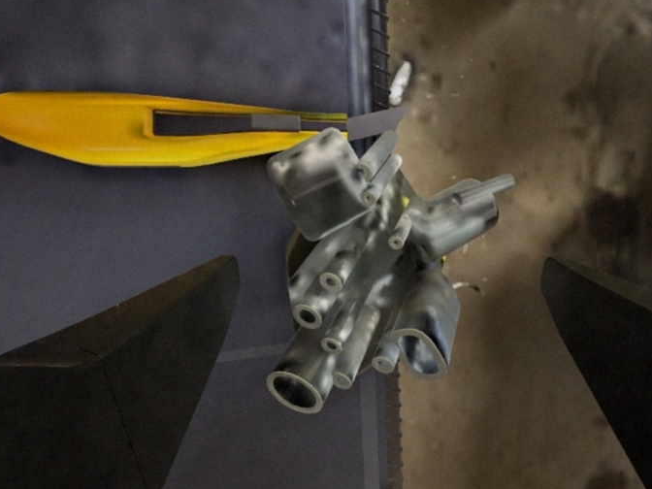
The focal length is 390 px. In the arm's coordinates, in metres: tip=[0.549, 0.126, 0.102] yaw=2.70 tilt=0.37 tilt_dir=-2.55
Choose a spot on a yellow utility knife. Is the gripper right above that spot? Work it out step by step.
Yellow utility knife: at (153, 136)
Where the gripper would land: (384, 268)
Offset right in the image ~ -0.072 m
Offset up in the image ~ 0.041 m
Image right, in the arm's axes = (cos(yaw), sin(yaw)) = (cos(2.70), sin(2.70)) = (-0.904, 0.427)
Image up, in the arm's axes = (-sin(yaw), cos(yaw)) = (-0.427, -0.904)
Move = offset right * image right + offset up * image up = -0.072 * (-0.904, 0.427) + 0.041 * (-0.427, -0.904) = (0.048, -0.068) m
New position = tip + move = (0.549, 0.126) + (0.048, -0.068) = (0.597, 0.058) m
Length of the move = sqrt(0.048**2 + (-0.068)**2) = 0.083 m
Lined up (within 0.02 m)? 0.083 >= 0.02, so no
